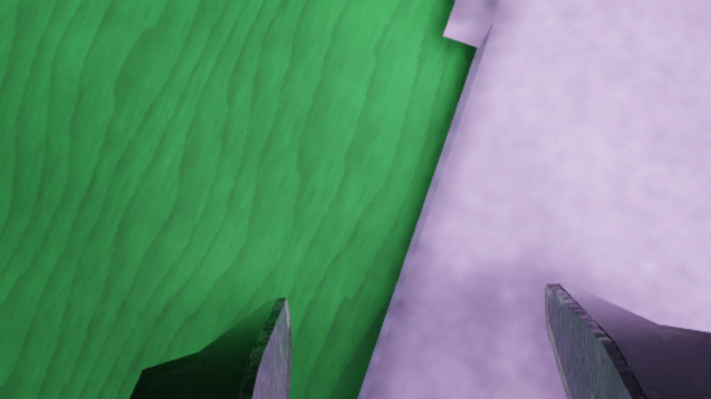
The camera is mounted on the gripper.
The spot at (16, 368), left or right of the fingertips, and how much (metres)?
0.064m to the left
Along the approach direction, how far is the spot at (16, 368) past the fingertips (metres)?
around 0.018m
Vertically, in the gripper's view, how far is the spot at (16, 368) from the jaws' center line (metres)?
0.019m down
